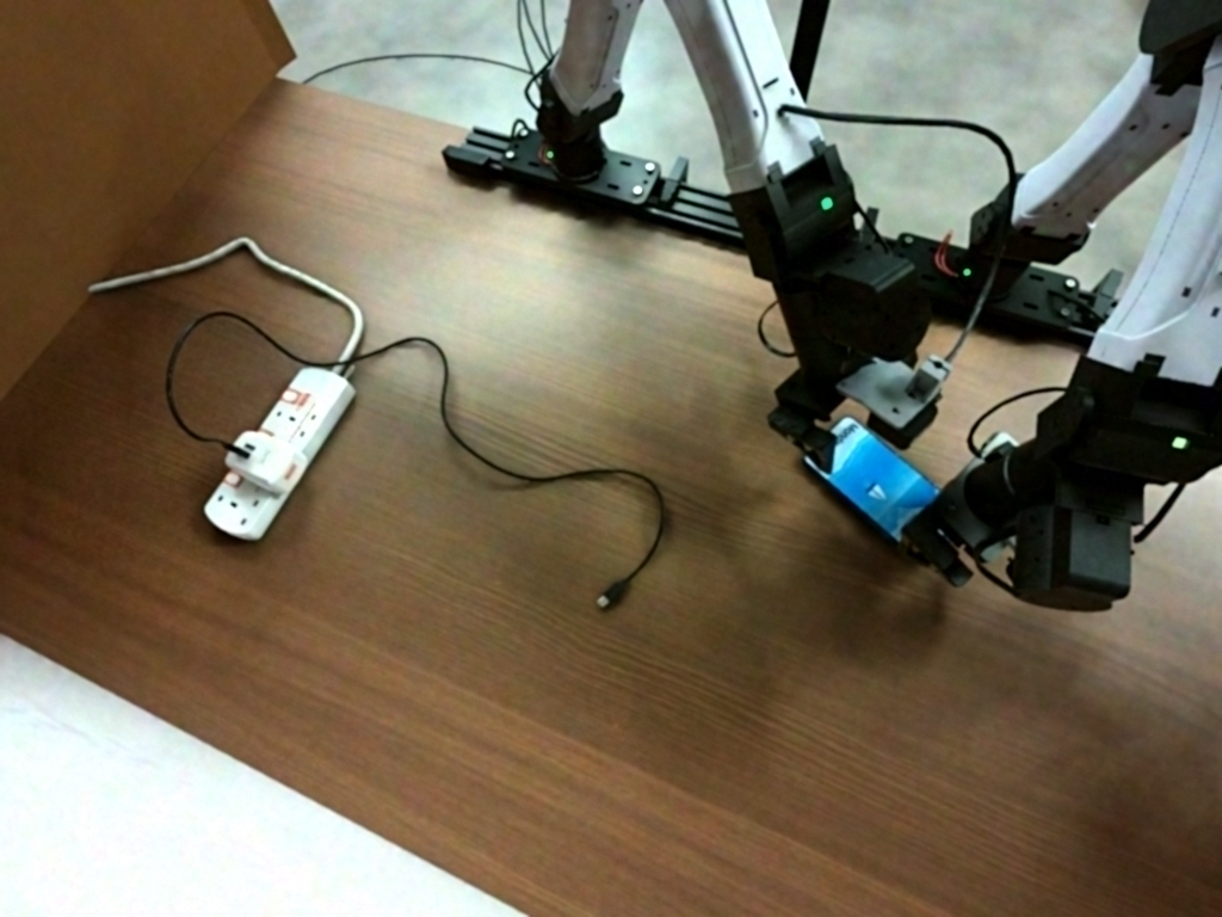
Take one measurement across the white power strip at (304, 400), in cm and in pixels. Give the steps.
Real span ≈ 6.5 cm
Edge pixels: (288, 389), (336, 422)
Span in pixels = √((336 - 288)² + (422 - 389)²) = 58 px
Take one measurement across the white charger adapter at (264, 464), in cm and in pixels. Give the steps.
Real span ≈ 5.0 cm
Edge pixels: (255, 483), (277, 439)
Span in pixels = √((277 - 255)² + (483 - 439)²) = 49 px
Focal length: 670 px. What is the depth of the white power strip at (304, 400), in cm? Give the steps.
Distance = focal length · real span / span in pixels = 670 · 6.5 / 58 = 75.1 cm
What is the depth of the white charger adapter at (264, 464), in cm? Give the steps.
Distance = focal length · real span / span in pixels = 670 · 5.0 / 49 = 68.4 cm
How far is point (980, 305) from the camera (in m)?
0.602
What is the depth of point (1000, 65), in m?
1.907
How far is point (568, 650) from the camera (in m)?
0.659
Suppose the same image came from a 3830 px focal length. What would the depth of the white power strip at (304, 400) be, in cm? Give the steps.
Distance = focal length · real span / span in pixels = 3830 · 6.5 / 58 = 429.2 cm
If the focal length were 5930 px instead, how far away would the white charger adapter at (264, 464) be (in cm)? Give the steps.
Distance = focal length · real span / span in pixels = 5930 · 5.0 / 49 = 605.1 cm
